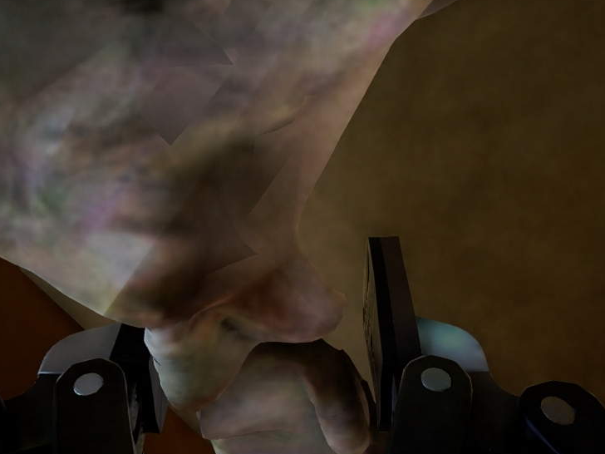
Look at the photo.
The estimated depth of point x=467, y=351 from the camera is 0.121 m.
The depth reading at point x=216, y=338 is 0.112 m.
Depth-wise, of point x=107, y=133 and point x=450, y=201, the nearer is point x=107, y=133.
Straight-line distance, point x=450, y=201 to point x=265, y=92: 0.098 m.
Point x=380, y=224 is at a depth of 0.190 m.
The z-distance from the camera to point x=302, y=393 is 0.143 m.
